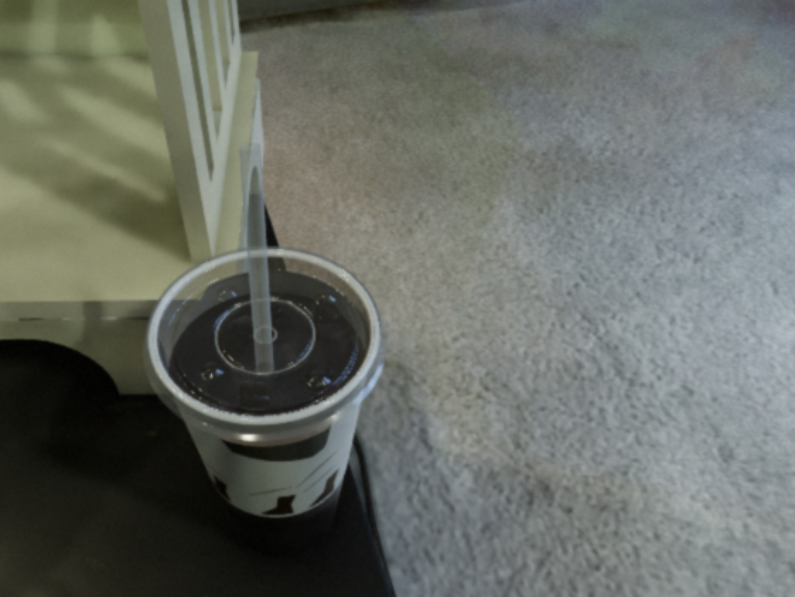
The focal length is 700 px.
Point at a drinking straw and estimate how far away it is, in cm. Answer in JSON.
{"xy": [253, 248], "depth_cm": 24.9}
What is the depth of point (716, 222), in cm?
115.3
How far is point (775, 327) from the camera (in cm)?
100.6
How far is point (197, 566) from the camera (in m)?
0.368
